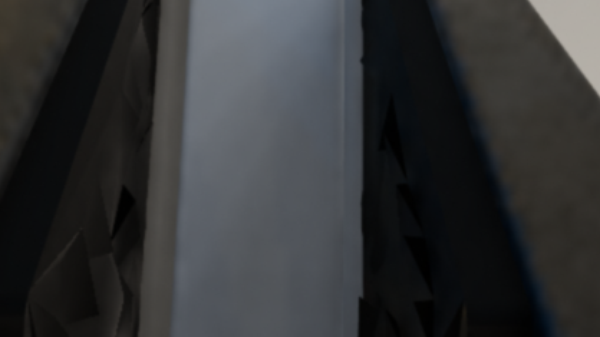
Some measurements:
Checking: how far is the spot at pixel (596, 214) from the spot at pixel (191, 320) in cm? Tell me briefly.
From the spot at pixel (596, 214) to the spot at pixel (191, 320) it is 2.8 cm.
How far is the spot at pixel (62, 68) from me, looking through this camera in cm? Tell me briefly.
The camera is separated from the spot at pixel (62, 68) by 5.0 cm.
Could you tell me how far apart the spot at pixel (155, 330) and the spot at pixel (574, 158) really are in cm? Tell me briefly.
Straight-line distance, the spot at pixel (155, 330) to the spot at pixel (574, 158): 2.9 cm.
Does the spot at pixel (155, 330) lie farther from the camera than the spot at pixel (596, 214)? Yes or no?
yes
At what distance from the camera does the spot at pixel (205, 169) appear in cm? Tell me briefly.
Along the camera's viewing axis, the spot at pixel (205, 169) is 6.4 cm out.
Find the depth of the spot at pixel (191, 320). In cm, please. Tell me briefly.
The range from the camera to the spot at pixel (191, 320) is 6.2 cm.
